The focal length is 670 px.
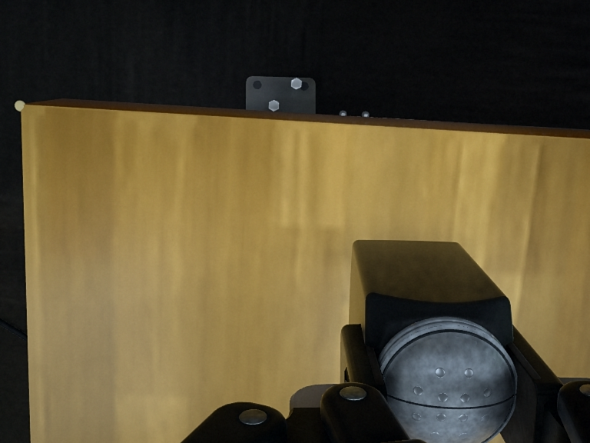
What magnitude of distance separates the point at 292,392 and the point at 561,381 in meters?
0.128

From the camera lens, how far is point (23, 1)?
0.902 metres

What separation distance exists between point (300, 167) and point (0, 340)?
0.921m

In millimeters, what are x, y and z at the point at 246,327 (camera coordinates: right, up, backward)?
(-18, -39, -243)

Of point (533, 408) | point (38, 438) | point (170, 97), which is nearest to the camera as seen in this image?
point (533, 408)

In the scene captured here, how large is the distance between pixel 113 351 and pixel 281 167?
0.092 meters

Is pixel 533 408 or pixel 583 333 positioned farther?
pixel 583 333

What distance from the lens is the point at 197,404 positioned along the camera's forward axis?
249mm

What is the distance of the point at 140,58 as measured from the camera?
0.922m

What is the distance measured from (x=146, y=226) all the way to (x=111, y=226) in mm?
12

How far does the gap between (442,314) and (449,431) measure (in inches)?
0.96

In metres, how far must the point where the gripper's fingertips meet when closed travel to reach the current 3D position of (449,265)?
0.025

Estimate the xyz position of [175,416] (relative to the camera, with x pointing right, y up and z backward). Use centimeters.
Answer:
(-4.5, -7.3, -25.0)

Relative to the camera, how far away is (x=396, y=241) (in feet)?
0.656

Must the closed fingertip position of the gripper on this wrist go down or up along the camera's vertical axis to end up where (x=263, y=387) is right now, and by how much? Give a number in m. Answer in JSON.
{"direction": "down", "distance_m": 0.028}

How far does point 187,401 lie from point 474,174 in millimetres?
134

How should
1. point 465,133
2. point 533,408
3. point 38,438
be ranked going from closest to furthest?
point 533,408 → point 465,133 → point 38,438

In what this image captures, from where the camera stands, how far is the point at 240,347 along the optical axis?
0.803 feet

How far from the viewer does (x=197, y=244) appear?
236mm

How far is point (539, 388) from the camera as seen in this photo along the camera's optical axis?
130 mm

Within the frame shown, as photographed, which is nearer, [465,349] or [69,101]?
[465,349]

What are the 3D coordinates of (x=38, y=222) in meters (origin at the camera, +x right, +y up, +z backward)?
(-0.090, 0.000, -0.233)

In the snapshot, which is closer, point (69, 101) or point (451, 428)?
point (451, 428)

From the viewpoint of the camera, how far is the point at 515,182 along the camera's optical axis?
0.765ft

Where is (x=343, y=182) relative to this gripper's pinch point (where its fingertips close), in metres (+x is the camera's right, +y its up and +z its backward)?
(-0.015, 0.048, -0.063)

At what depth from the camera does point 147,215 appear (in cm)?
23.3

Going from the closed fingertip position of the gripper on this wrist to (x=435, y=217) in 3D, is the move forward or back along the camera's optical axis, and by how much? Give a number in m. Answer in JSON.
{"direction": "forward", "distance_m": 0.066}
